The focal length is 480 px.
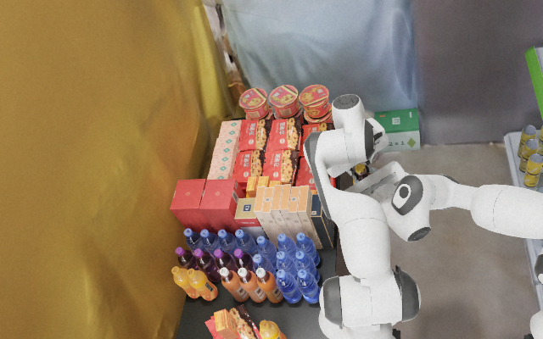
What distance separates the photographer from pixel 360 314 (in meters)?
1.027

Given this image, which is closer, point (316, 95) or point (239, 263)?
point (239, 263)

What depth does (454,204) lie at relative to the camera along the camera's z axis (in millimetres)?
1294

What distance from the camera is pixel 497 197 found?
1053 millimetres

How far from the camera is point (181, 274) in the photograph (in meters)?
1.803

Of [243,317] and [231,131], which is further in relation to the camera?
[231,131]

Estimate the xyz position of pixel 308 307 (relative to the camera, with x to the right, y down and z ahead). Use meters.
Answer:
(0.137, 0.511, 1.784)

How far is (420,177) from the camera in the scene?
4.160ft

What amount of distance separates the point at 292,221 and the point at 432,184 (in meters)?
0.619

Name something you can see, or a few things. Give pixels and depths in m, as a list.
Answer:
- noodle packet [287,129]: 2.139 m
- long carton [276,208]: 1.733 m
- noodle tub [319,97]: 2.117 m

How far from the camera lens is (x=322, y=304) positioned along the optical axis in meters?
1.057

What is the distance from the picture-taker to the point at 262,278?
169.0 centimetres

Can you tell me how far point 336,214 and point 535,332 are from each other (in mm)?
608

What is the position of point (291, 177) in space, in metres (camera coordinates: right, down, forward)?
(0.083, 0.033, 2.000)

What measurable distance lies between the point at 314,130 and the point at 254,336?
0.917 meters

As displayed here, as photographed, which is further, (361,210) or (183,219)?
(183,219)

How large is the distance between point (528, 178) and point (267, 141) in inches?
53.40

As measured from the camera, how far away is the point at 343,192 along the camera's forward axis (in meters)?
1.118
